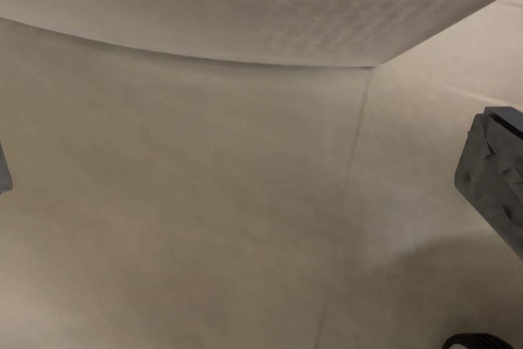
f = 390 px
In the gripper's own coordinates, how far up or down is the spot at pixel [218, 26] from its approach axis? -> 3 cm down
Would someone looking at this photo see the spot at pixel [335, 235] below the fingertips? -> yes
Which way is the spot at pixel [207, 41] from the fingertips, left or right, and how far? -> 4 cm to the left
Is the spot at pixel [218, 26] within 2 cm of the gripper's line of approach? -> no
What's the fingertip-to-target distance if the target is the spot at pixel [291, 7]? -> approximately 25 cm
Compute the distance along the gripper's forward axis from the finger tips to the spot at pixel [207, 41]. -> approximately 36 cm
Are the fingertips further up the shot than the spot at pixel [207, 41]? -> no
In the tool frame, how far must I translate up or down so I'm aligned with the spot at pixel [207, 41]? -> 6 cm down
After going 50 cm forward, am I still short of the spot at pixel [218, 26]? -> no
